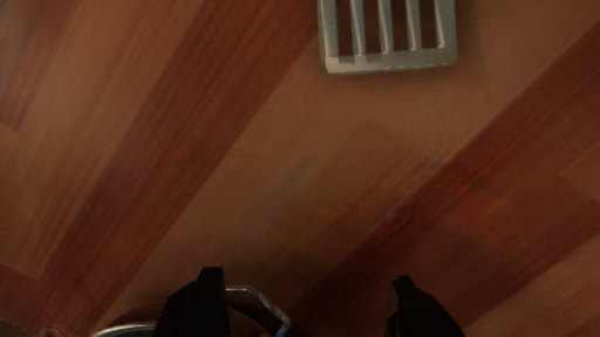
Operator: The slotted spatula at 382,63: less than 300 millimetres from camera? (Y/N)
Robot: Y
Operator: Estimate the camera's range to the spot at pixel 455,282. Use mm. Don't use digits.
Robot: two hundred thirteen millimetres
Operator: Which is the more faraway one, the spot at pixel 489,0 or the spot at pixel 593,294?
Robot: the spot at pixel 593,294
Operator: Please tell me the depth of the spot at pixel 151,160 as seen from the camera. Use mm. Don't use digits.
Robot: one hundred ninety-three millimetres
